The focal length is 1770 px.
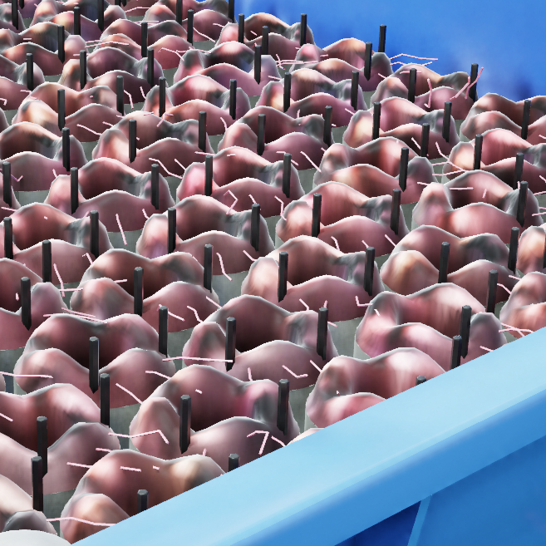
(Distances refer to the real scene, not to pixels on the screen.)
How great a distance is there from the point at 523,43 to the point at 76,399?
0.264 metres

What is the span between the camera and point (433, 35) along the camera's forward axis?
602mm

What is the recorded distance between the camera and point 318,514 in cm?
24.8

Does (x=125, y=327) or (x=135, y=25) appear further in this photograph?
(x=135, y=25)

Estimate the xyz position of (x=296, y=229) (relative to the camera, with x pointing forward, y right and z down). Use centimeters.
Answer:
(45.8, 0.6, -1.1)

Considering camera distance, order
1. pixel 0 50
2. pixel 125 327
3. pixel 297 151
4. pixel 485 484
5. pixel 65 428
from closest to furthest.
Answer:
pixel 485 484
pixel 65 428
pixel 125 327
pixel 297 151
pixel 0 50

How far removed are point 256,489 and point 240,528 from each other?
11mm

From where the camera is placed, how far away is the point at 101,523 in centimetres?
32.4

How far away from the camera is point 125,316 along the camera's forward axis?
15.67 inches

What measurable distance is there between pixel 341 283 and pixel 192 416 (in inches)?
2.46

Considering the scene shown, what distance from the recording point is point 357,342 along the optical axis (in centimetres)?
40.9

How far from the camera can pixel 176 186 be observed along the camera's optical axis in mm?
501

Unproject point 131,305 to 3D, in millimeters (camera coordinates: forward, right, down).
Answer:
(410, -33, 8)

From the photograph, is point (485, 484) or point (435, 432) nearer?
point (435, 432)

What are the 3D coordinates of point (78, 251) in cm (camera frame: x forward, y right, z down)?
(43.5, -4.8, -0.5)

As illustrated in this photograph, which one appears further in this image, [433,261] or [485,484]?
[433,261]

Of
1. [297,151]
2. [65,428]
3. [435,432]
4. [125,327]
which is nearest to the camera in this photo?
[435,432]

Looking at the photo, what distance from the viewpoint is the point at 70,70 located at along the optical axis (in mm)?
559

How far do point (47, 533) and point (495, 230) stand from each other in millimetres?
200

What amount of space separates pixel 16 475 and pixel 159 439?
31mm

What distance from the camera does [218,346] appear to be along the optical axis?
1.279ft

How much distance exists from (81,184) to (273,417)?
0.137 meters

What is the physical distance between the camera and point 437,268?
1.481ft
